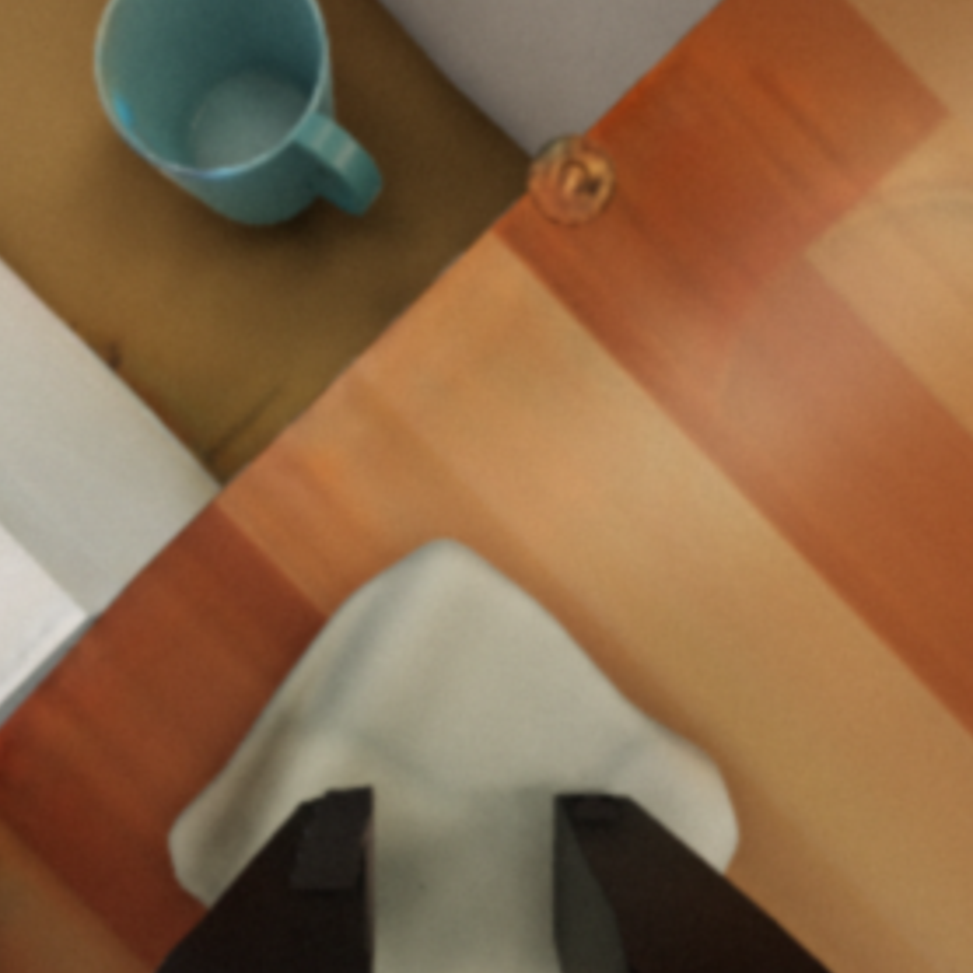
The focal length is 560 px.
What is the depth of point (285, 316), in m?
0.185
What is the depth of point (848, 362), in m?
0.084
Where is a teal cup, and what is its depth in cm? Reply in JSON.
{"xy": [250, 71], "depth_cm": 17.6}
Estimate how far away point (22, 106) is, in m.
0.182
